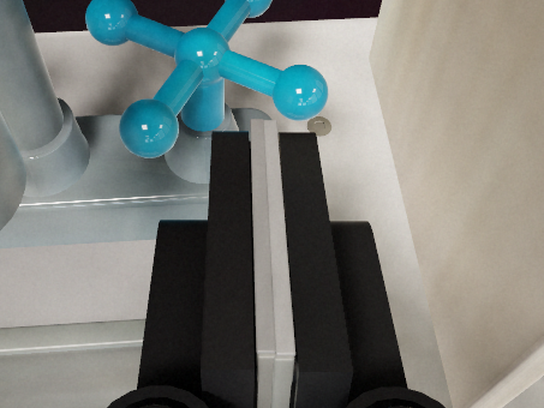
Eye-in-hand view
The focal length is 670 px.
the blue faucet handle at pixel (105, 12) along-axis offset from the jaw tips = 6.5cm.
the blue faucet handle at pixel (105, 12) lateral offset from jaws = Left by 3.4cm.
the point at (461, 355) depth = 15.8cm.
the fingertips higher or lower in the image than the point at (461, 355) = Higher.
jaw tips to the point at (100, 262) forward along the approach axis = 5.3cm.
